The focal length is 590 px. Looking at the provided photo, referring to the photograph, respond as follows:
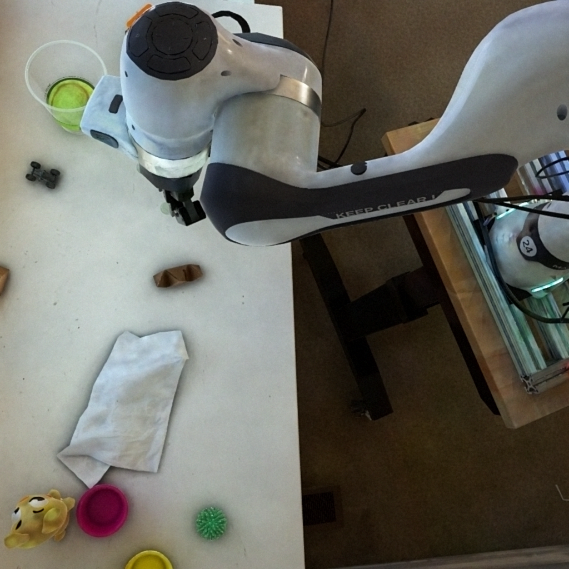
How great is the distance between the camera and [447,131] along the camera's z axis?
437 mm

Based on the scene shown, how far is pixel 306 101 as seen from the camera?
0.502m

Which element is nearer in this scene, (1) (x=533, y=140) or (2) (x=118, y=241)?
(1) (x=533, y=140)

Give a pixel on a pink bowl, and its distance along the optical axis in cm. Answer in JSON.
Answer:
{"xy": [111, 511], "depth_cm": 72.7}

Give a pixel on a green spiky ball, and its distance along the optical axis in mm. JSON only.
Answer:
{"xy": [213, 528], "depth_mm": 719}

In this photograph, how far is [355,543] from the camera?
1.859 meters

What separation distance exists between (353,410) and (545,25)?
1599 millimetres

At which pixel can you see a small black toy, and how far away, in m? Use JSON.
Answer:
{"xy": [47, 175], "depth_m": 0.785}

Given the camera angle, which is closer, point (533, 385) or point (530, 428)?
point (533, 385)

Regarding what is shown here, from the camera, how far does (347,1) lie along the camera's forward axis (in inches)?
88.96

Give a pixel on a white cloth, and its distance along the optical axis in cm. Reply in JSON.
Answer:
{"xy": [107, 424], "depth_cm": 73.0}

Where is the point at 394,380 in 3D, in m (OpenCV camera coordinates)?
(0.372, 0.327, 1.992)

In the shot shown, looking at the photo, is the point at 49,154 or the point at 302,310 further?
the point at 302,310

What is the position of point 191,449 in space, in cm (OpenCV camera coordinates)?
(-12.1, 21.6, 76.7)

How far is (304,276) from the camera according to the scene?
2002mm

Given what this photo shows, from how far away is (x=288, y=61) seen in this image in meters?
0.499

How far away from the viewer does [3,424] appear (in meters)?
0.727

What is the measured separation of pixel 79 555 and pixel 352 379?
1335 millimetres

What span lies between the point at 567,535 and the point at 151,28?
2.161m

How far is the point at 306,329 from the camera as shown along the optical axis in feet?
6.450

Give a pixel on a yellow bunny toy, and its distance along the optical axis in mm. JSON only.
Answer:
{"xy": [45, 518], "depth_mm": 602}

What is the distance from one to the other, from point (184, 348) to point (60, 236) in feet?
0.738
